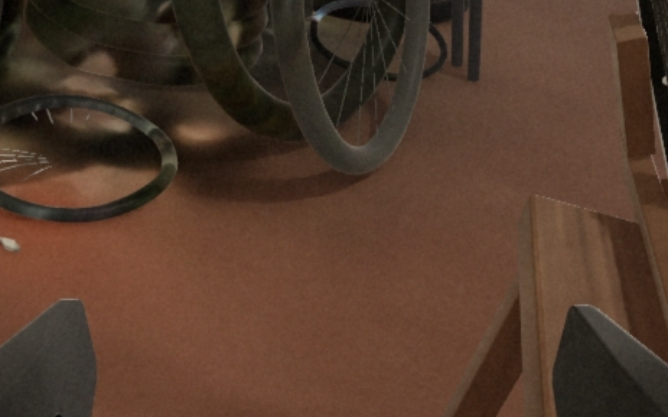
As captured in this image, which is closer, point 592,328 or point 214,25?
point 592,328

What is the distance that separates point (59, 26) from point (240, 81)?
444 mm

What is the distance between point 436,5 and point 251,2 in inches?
25.85

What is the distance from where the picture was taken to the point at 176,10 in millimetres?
1101

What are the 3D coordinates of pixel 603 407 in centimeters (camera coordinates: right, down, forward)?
(3.0, 2.2, 9.5)

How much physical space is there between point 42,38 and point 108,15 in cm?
14.7

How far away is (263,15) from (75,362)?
148.3 centimetres

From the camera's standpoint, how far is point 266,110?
123.5cm

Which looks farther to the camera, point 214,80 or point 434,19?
point 434,19

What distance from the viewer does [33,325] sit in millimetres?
97

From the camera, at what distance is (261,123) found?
49.00 inches

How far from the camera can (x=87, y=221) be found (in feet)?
3.552

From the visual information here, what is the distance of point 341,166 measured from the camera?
48.20 inches

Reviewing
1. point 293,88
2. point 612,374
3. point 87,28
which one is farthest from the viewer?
point 87,28

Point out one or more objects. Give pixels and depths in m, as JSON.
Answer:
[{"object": "grey wheel", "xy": [299, 80], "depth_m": 1.077}, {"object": "dark curved bands", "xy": [121, 5], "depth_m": 1.336}]

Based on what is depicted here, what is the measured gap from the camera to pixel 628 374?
8.8 centimetres

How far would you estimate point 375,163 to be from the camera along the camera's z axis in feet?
4.336

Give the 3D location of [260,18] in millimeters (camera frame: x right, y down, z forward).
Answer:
(-133, -344, 1520)
